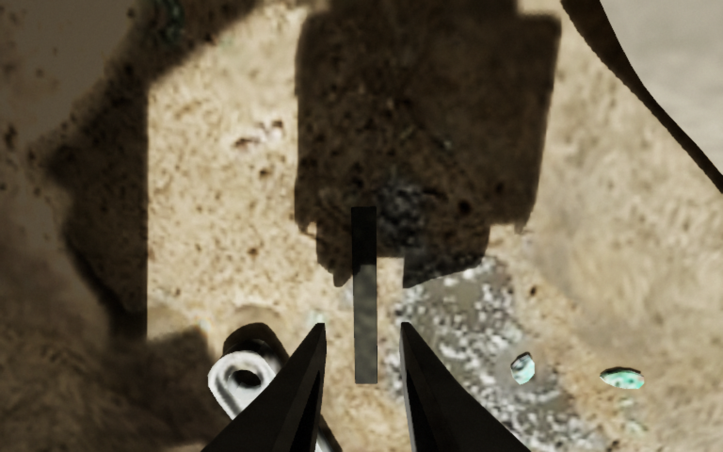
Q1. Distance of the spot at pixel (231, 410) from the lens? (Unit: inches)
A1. The spot at pixel (231, 410) sits about 4.3 inches away.

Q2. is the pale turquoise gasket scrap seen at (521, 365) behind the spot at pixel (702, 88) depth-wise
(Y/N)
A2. Y

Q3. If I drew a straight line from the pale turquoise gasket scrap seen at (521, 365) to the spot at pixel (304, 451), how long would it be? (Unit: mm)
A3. About 101 millimeters, straight-line.

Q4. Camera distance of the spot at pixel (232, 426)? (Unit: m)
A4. Looks like 0.044 meters.

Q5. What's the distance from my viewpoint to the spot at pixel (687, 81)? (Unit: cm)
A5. The spot at pixel (687, 81) sits about 6.2 centimeters away.

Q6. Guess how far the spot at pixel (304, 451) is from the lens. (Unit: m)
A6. About 0.066 meters from the camera.

